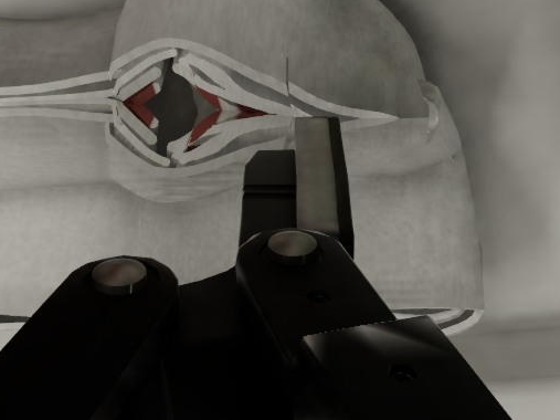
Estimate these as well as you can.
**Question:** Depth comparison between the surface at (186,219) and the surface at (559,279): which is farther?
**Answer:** surface at (559,279)

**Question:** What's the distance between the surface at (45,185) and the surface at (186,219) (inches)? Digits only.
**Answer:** 1.3

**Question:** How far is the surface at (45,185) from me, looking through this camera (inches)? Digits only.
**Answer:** 10.0

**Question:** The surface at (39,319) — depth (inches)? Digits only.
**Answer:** 4.5

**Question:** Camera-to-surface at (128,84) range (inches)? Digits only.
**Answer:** 8.8

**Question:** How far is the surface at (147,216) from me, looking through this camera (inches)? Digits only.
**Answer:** 9.7

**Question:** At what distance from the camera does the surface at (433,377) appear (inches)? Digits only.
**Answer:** 3.8

